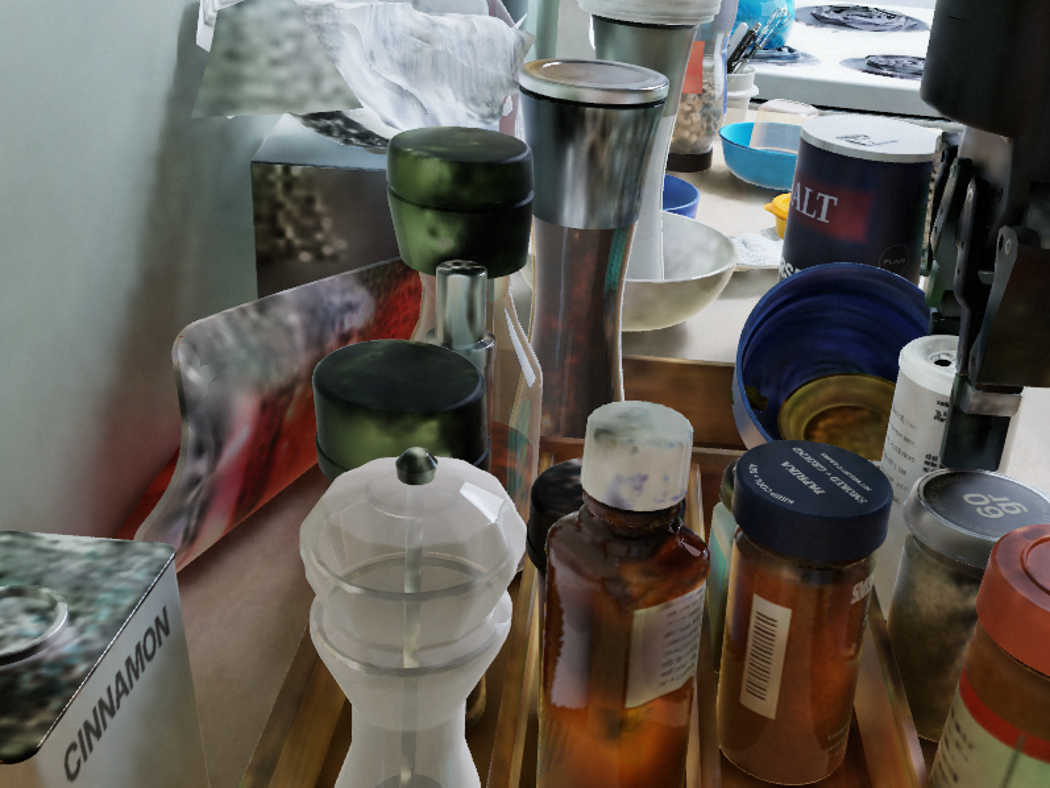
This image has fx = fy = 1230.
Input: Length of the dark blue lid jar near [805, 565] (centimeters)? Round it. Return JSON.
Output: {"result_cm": 11}
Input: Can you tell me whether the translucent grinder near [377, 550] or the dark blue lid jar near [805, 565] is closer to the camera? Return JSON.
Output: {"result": "translucent grinder"}
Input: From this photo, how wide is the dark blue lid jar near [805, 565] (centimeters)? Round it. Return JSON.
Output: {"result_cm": 4}
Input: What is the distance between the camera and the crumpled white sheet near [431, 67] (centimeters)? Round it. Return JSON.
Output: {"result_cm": 62}
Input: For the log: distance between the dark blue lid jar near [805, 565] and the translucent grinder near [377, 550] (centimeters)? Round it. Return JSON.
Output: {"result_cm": 14}
